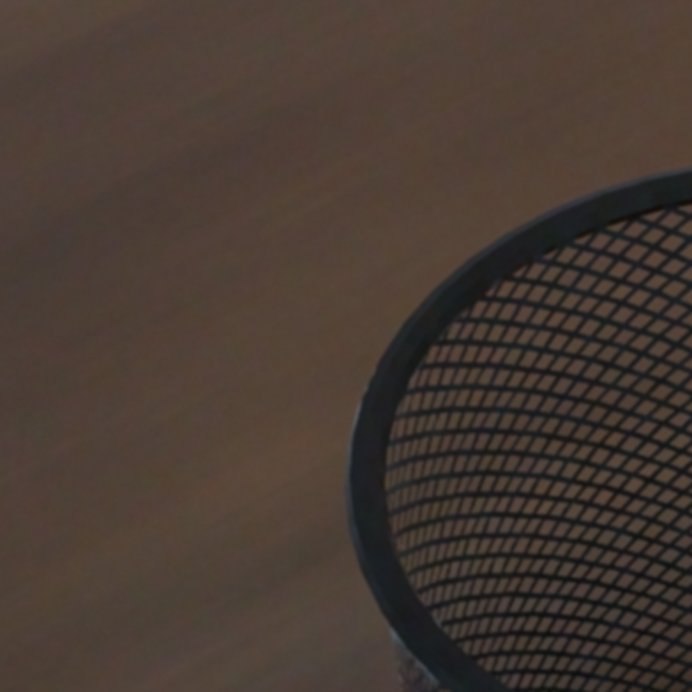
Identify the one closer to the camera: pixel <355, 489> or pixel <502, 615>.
Pixel <355, 489>.
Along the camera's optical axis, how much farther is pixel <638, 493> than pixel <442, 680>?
0.08 meters.
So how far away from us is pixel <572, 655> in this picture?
0.42 meters.
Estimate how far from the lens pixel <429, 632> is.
0.33 meters.
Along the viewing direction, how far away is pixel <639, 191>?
0.38 meters.
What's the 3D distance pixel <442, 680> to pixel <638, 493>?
0.08 meters.
